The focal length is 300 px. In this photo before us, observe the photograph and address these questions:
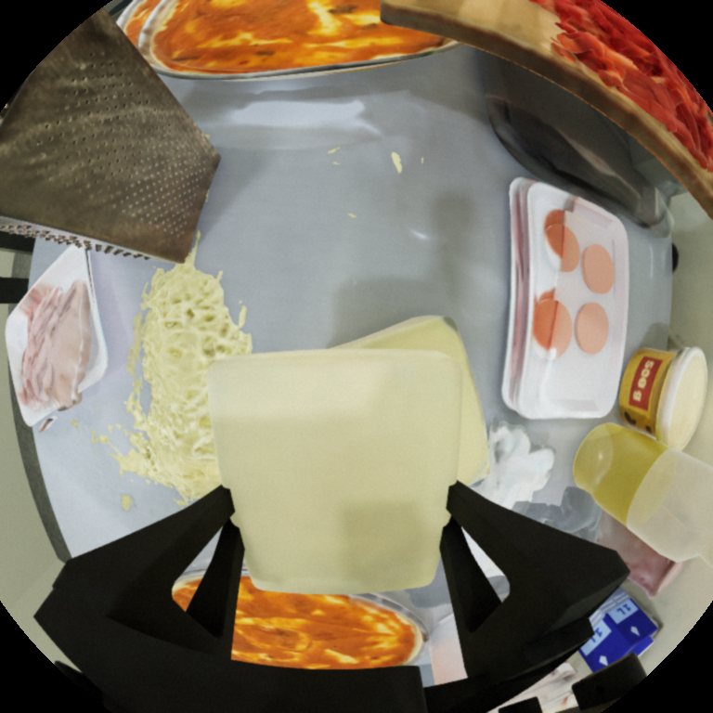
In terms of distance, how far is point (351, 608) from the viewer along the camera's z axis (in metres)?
0.236

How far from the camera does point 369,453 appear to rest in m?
0.084

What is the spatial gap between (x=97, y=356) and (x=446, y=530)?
28.3cm

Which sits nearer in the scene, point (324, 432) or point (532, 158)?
point (324, 432)

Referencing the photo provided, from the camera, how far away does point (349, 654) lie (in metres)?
0.256

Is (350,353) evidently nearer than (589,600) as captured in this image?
No

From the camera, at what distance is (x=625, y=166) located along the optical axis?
176 millimetres

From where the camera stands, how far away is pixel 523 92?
165mm

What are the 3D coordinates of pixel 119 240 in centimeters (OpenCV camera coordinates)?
(-12.7, -6.2, 11.5)

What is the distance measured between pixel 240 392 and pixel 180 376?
0.129m

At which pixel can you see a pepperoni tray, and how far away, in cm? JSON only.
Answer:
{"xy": [563, 276], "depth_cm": 20.0}

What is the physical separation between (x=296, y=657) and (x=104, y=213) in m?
0.512

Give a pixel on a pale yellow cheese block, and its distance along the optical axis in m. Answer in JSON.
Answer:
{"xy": [304, 474], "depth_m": 0.084}

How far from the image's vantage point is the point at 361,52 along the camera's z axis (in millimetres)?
144

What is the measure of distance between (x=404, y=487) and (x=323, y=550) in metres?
0.038

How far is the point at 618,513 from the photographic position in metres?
0.161

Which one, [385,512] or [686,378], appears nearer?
[385,512]

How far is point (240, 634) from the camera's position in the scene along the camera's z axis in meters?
0.243

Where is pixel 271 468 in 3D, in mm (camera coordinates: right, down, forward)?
(-26, 34, 84)
